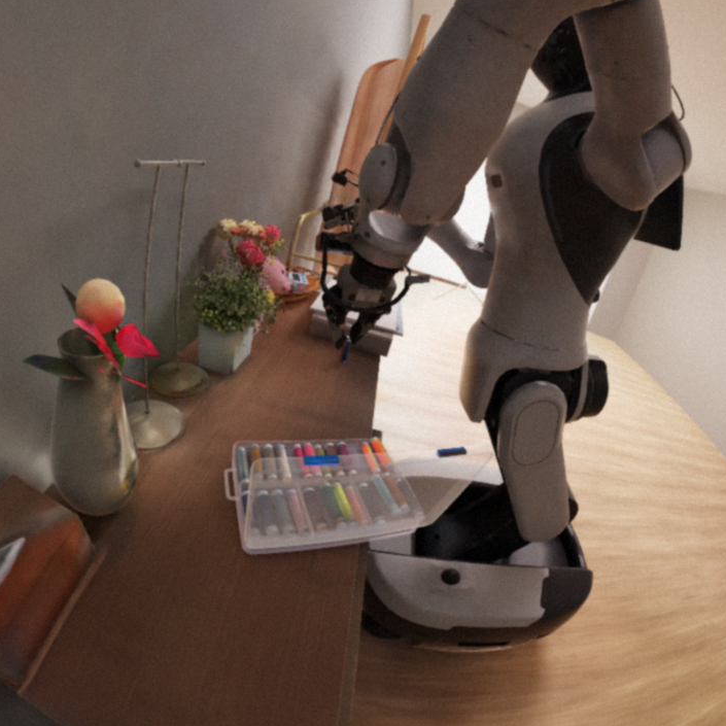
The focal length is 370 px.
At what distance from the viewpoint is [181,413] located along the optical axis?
0.544m

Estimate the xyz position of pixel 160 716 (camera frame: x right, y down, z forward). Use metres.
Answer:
(-0.181, 0.310, 0.183)

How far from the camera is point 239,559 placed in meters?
0.364

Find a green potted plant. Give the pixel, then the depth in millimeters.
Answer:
[228, 319], 588 millimeters

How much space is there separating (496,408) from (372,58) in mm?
1900

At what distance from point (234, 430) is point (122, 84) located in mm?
506

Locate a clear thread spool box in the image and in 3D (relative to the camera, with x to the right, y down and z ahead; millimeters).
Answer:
(402, 493), at (37, 125, 339)

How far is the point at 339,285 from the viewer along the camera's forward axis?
17.91 inches

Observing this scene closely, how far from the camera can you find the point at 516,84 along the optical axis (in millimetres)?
225

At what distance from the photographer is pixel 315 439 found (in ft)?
1.910

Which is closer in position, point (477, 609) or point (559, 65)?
point (559, 65)

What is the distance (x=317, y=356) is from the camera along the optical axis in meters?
0.818

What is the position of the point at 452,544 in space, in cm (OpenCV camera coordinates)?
(25.4, 52.3, 95.9)

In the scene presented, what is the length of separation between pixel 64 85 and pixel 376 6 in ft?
5.363

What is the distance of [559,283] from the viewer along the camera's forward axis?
530 millimetres

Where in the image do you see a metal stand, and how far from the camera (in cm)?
(167, 384), 57.6 cm

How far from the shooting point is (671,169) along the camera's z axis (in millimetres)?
281

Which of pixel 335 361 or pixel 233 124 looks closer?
pixel 233 124

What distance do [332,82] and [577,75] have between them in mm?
943

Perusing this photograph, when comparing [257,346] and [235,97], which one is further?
[257,346]
